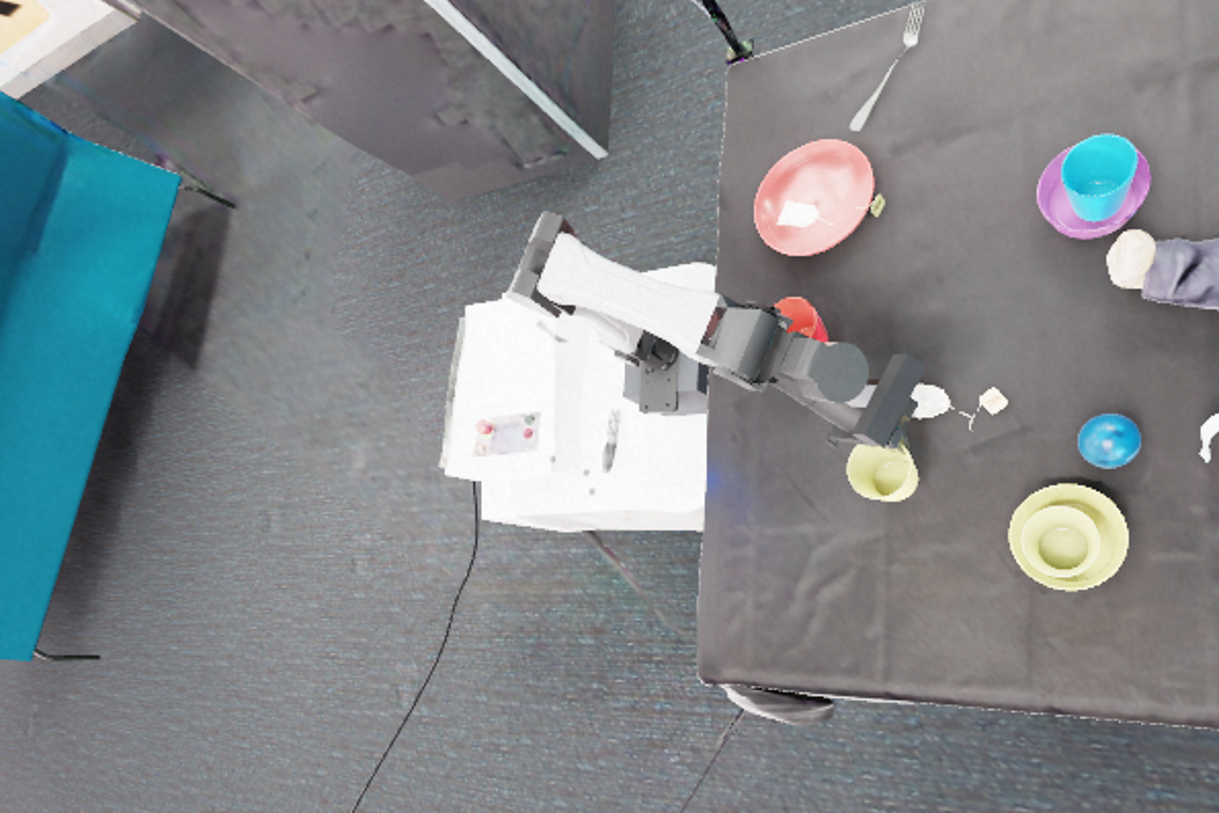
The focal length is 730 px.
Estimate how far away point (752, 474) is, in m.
1.072
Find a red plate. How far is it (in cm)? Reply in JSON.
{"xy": [822, 177], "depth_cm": 109.7}
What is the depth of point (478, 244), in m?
2.279
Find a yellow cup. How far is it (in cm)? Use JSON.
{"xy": [869, 461], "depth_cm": 91.7}
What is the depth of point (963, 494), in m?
0.926
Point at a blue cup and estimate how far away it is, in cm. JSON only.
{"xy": [1099, 185], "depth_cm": 90.5}
